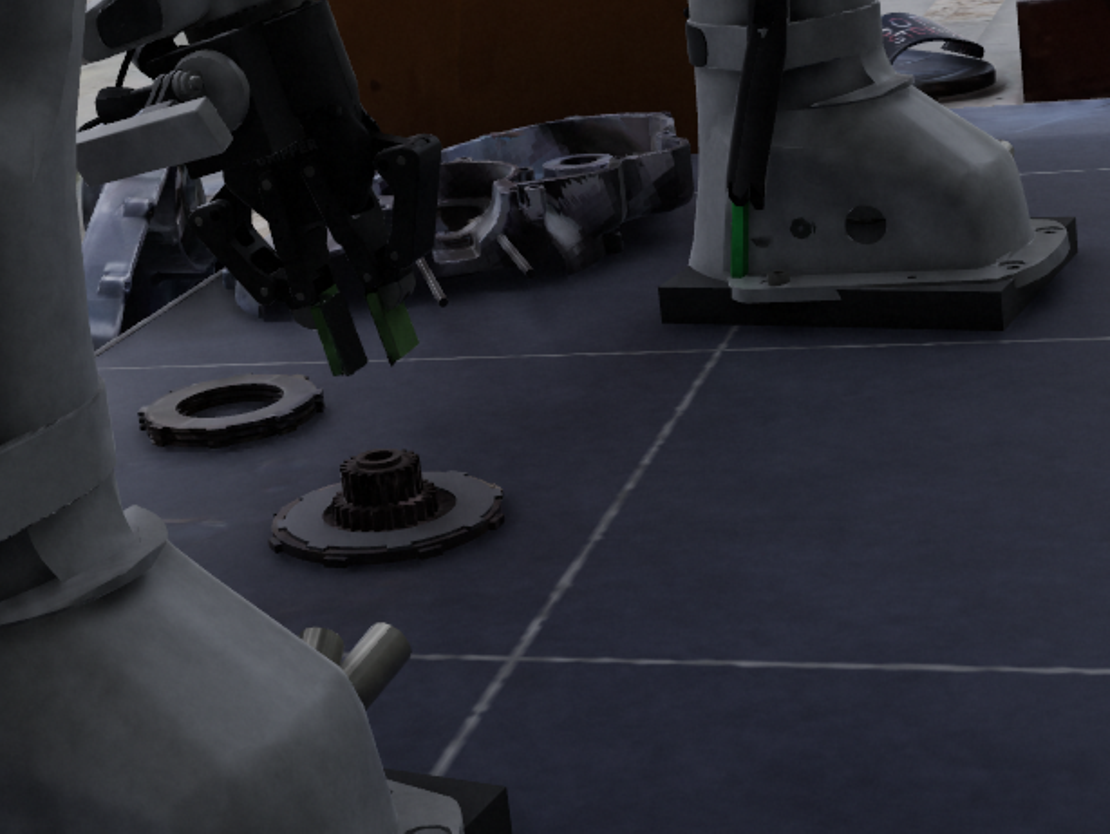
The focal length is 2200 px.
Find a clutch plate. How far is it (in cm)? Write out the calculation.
Position in the image: (291, 400)
Opposite edges: (144, 419), (316, 387)
Apparent size = √((316 - 144)² + (419 - 387)²) = 175 px
True size ≈ 9.9 cm
Depth = focal length × true size / apparent size = 2200 × 9.9 / 175 = 124.5 cm
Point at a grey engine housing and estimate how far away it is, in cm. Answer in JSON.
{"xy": [586, 158], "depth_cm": 164.3}
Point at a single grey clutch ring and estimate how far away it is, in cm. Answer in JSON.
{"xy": [301, 520], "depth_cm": 104.3}
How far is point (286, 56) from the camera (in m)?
1.01
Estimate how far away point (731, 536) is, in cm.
97.0
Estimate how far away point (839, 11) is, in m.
1.27
